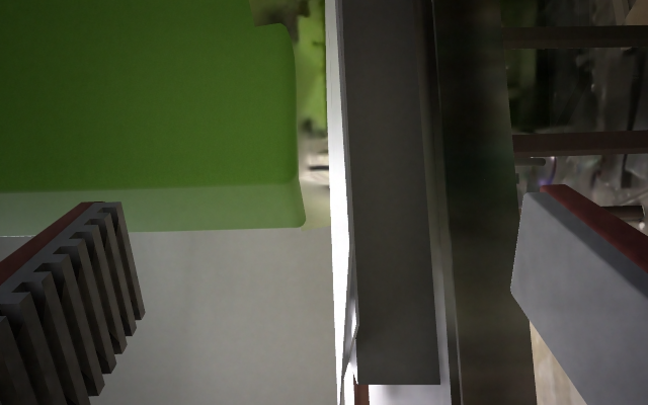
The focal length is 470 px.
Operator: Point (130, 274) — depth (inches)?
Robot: 2.8 inches
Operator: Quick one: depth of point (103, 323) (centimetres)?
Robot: 6.3 centimetres
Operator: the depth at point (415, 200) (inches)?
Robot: 6.4 inches
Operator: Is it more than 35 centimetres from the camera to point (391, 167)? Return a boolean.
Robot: False
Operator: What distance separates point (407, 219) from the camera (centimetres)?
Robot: 16.2 centimetres
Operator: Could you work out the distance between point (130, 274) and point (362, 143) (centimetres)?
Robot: 11.1 centimetres
